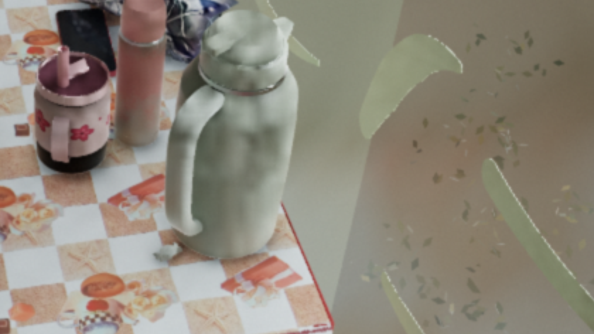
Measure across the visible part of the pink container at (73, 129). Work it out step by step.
True span ~ 9.9 cm
Edge pixels: (34, 129), (108, 129)
Span in pixels = 108 - 34 = 74 px
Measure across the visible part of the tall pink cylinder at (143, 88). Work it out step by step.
True span ~ 6.4 cm
Edge pixels: (116, 87), (162, 90)
Span in pixels = sqrt((162 - 116)**2 + (90 - 87)**2) = 46 px
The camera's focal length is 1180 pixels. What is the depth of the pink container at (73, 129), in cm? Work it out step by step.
Depth = focal length * true span / span in pixels = 1180 * 9.9 / 74 = 157.9 cm
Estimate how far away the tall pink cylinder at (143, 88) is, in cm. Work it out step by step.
Depth = focal length * true span / span in pixels = 1180 * 6.4 / 46 = 164.2 cm
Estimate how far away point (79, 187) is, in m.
1.615
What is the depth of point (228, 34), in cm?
136.8
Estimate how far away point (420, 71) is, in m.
1.229
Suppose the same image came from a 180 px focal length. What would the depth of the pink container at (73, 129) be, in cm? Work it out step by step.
Depth = focal length * true span / span in pixels = 180 * 9.9 / 74 = 24.1 cm
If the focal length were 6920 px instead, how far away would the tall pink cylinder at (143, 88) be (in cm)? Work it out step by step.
Depth = focal length * true span / span in pixels = 6920 * 6.4 / 46 = 962.8 cm
